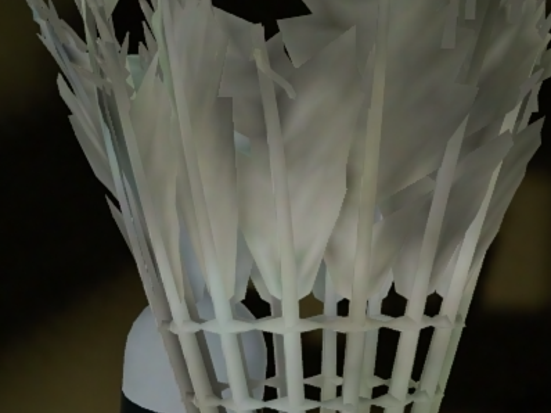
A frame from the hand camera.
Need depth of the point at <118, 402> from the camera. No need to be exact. 18 cm
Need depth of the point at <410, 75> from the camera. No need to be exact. 8 cm
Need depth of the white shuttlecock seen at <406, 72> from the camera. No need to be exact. 8 cm
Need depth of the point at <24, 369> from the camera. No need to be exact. 18 cm
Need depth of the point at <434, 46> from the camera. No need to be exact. 8 cm
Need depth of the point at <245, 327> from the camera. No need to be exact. 9 cm
